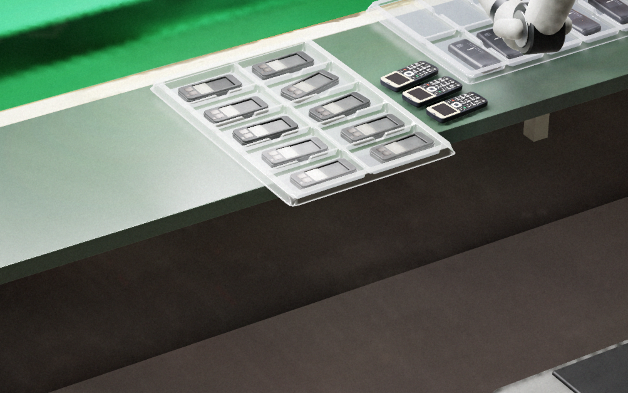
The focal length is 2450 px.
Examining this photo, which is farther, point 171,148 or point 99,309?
point 99,309

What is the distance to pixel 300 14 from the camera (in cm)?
457.2

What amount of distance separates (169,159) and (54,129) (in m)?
0.222

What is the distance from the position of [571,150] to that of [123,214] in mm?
1865

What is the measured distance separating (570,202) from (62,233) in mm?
1774

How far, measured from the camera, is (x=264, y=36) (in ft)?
14.740

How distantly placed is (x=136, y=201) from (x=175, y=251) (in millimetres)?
1206

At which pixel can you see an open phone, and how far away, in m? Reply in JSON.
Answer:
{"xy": [300, 86], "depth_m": 4.301}

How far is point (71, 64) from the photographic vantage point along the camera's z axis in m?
4.388

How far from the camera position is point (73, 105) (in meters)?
4.250

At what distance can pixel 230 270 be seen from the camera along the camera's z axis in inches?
201.93

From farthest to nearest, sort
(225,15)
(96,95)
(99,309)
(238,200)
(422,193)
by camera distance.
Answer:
1. (422,193)
2. (99,309)
3. (225,15)
4. (96,95)
5. (238,200)

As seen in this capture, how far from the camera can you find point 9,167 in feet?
13.346

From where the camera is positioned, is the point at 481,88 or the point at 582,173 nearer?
the point at 481,88

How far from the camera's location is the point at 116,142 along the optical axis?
163.19 inches

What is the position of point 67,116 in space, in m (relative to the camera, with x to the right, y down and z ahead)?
(-0.423, -0.138, 4.218)

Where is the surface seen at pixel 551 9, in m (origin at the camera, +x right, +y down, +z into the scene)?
(0.389, -0.307, 4.018)

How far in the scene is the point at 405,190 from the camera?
5416 mm
